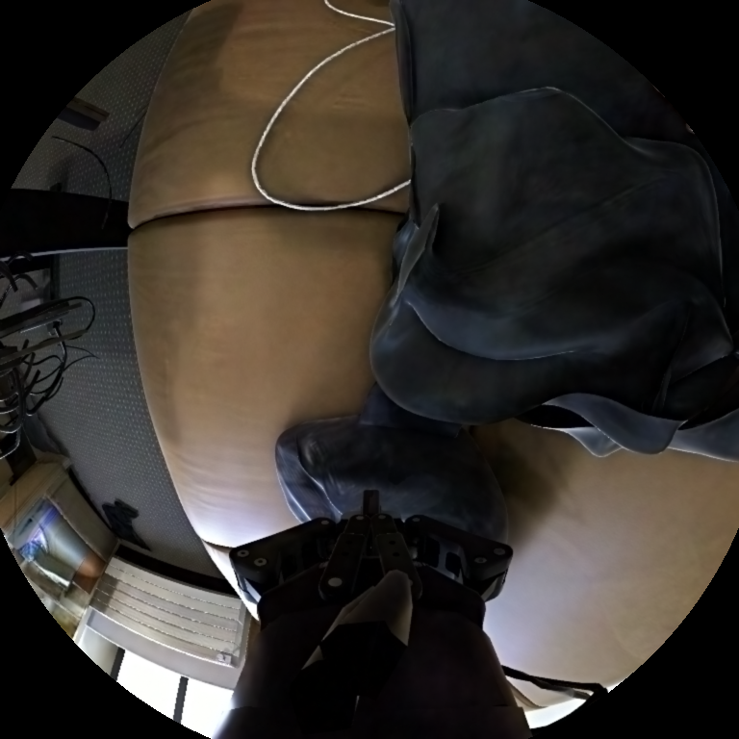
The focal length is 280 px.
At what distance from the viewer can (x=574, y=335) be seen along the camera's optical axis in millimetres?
123

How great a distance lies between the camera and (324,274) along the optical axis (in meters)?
0.28

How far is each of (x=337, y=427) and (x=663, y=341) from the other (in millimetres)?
304

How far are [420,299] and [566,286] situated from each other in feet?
0.30

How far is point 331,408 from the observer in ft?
1.07

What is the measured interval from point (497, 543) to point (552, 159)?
198mm

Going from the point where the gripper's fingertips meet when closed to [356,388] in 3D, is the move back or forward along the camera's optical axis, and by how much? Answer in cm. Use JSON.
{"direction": "forward", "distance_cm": 14.4}

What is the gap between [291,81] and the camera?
7.14 inches

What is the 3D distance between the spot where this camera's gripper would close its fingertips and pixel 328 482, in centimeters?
7.4

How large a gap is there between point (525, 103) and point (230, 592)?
2.12 meters

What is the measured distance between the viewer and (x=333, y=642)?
0.42 inches

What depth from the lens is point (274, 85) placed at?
0.18 metres

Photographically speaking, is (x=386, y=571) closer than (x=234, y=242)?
Yes

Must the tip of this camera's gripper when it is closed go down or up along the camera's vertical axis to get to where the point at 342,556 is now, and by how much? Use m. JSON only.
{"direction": "up", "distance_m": 0.018}

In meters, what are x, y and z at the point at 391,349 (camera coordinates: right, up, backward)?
(0.019, 0.017, -0.236)

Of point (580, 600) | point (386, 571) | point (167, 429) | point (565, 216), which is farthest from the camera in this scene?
point (167, 429)

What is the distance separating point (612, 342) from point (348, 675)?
0.16 metres

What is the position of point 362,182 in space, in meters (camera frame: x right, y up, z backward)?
(-0.008, 0.199, -0.249)

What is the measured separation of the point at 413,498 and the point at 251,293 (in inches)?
9.96

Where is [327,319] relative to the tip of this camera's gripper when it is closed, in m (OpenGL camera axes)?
(-0.046, 0.146, -0.112)

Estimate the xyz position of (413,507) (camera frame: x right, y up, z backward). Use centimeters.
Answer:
(3.4, -10.9, -19.8)

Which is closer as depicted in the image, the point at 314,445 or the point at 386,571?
the point at 386,571

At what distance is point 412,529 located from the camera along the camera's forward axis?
12.2cm

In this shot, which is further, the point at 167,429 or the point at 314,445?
the point at 167,429

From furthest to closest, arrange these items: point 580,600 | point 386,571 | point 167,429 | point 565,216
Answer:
point 167,429 → point 580,600 → point 565,216 → point 386,571

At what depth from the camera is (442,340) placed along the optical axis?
0.653ft

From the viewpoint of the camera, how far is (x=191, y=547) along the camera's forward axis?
1113 mm
